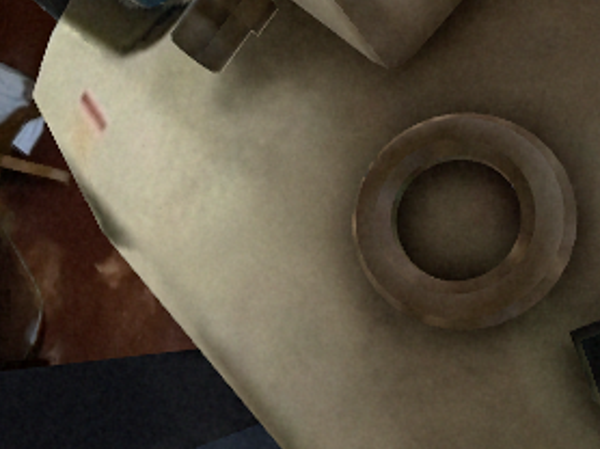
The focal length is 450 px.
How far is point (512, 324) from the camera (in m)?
0.071
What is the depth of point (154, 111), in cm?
12.4
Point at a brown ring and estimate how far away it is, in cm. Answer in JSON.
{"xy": [447, 298], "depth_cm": 7.0}
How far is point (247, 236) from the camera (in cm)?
10.0
